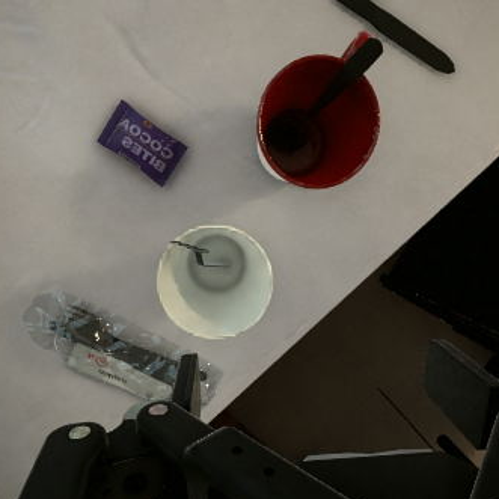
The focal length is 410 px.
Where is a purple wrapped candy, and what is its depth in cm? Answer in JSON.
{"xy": [133, 125], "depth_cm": 36.0}
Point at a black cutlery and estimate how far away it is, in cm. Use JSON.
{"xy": [154, 367], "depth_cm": 41.0}
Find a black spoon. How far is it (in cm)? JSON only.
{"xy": [288, 139], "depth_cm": 36.6}
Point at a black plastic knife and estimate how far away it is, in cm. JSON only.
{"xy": [416, 48], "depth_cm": 37.2}
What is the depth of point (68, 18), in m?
0.352
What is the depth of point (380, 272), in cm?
131.6
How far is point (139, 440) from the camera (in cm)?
10.4
